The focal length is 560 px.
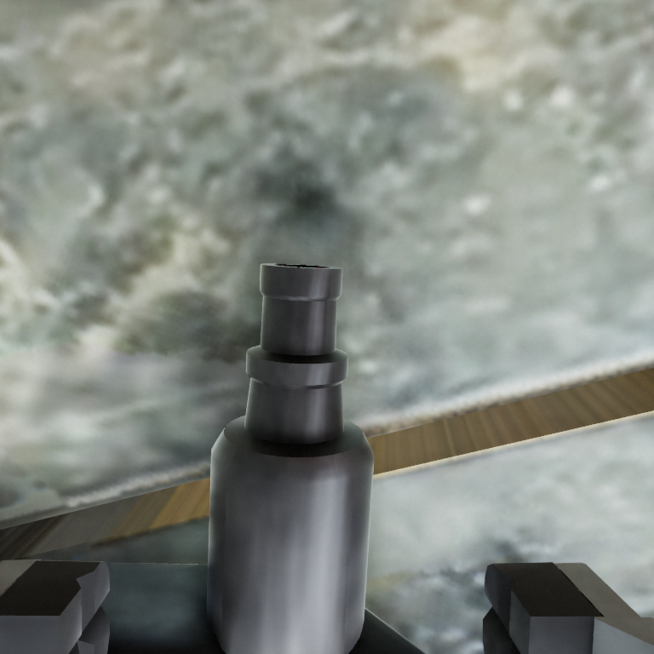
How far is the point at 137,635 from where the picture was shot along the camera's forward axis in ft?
0.355

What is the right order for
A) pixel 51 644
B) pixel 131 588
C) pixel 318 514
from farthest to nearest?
pixel 131 588, pixel 318 514, pixel 51 644

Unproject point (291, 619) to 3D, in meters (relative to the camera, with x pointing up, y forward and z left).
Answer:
(-0.053, 0.100, 0.006)

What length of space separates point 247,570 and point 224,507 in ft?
0.039

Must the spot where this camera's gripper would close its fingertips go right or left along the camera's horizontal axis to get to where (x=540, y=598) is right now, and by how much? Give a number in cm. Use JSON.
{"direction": "right", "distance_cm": 3.3}

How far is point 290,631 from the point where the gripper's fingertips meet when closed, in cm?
1.6

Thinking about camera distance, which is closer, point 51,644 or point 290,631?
point 51,644

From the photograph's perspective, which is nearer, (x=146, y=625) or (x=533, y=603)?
(x=533, y=603)

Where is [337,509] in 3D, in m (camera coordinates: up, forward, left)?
(-0.033, 0.100, -0.002)

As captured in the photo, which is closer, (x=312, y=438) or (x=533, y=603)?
(x=533, y=603)

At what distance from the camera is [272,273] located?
3.98 inches

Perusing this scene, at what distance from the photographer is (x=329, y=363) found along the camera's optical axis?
0.102 meters

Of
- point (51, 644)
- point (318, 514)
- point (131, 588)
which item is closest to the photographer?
point (51, 644)

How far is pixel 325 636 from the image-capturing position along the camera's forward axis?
4.05 inches

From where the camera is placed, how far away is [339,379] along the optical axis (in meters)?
0.104

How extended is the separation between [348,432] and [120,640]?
6.0cm

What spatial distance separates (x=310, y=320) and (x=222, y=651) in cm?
6.5

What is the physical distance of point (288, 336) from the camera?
0.334 ft

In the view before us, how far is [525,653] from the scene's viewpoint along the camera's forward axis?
0.072m

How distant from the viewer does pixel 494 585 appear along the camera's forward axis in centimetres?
8.4

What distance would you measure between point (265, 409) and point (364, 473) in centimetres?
2.2

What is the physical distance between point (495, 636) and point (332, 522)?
0.031 m

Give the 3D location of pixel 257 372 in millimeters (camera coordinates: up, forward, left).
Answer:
(-8, 103, 13)

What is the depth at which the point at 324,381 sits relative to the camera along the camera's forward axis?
0.102 meters

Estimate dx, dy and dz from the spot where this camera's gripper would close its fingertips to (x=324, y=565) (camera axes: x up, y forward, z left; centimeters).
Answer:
(0.1, 1.1, -0.4)

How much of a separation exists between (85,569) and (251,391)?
1.59 inches

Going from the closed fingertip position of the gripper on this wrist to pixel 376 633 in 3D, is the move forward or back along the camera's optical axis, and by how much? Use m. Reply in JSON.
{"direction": "forward", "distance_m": 0.028}
